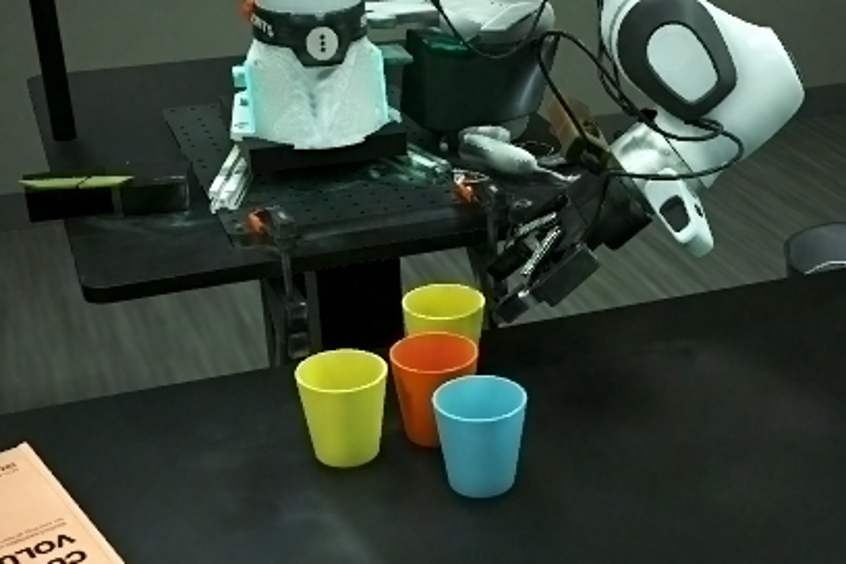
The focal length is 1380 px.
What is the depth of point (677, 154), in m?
1.22
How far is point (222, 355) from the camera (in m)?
2.96
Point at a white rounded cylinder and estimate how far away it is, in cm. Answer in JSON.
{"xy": [490, 154], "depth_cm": 154.7}
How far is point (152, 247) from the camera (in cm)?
137.2
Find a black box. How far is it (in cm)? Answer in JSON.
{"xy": [61, 193], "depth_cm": 142.1}
